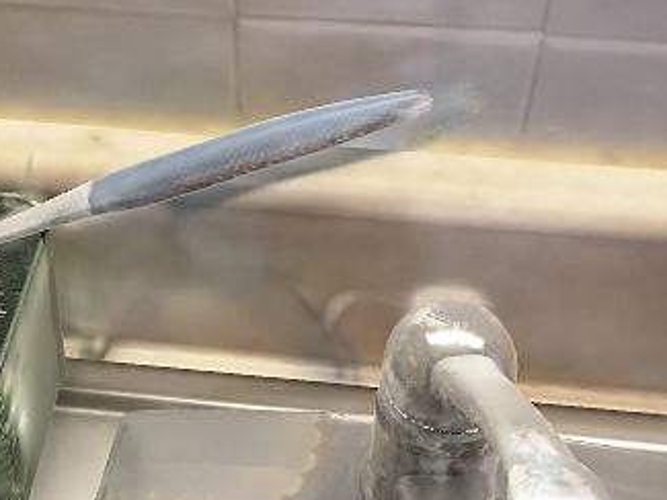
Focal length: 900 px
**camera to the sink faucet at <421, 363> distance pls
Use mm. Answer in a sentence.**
The sink faucet at <421, 363> lies at roughly 268 millimetres from the camera.

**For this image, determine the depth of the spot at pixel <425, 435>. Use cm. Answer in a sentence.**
The spot at pixel <425, 435> has a depth from the camera of 27.9 centimetres.

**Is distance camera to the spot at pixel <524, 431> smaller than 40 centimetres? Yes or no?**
Yes

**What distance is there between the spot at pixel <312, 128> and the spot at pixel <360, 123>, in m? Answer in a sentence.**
The estimated distance from the spot at pixel <360, 123> to the spot at pixel <312, 128> is 0.015 metres.

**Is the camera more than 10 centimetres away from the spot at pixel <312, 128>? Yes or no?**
Yes

